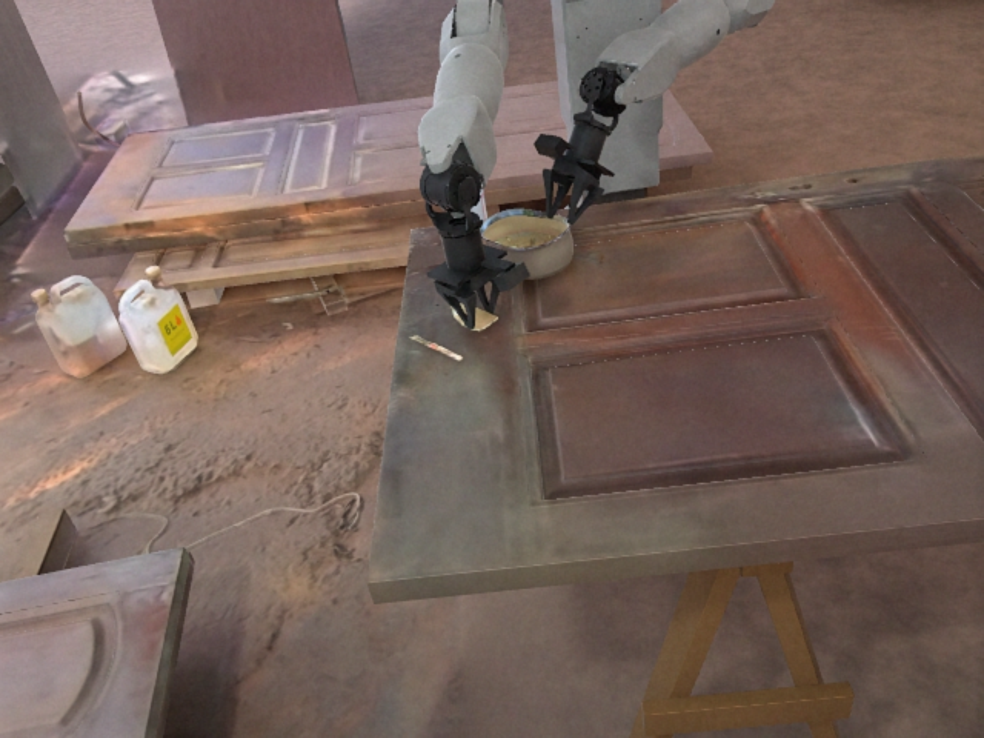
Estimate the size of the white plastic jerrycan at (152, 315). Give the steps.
Real span ≈ 28.1 cm
Edges: (136, 283), (177, 364)
Span in the image = √((177 - 136)² + (364 - 283)²) = 91 px
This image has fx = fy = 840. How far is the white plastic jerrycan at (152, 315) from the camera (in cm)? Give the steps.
Depth = focal length × real span / span in the image = 840 × 28.1 / 91 = 259.4 cm
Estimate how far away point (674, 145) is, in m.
2.924
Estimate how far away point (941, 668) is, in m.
1.534
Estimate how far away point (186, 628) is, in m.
1.867
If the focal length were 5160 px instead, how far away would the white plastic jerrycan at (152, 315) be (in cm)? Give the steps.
Depth = focal length × real span / span in the image = 5160 × 28.1 / 91 = 1593.4 cm
